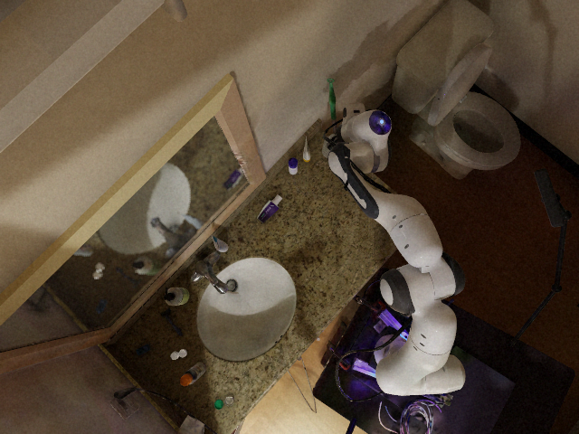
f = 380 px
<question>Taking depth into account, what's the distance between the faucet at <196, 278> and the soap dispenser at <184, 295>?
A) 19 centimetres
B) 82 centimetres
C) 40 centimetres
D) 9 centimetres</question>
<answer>D) 9 centimetres</answer>
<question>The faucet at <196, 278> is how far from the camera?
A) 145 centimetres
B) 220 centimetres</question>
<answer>A) 145 centimetres</answer>
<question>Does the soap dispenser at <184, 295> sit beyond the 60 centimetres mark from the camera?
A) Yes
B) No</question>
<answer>A) Yes</answer>
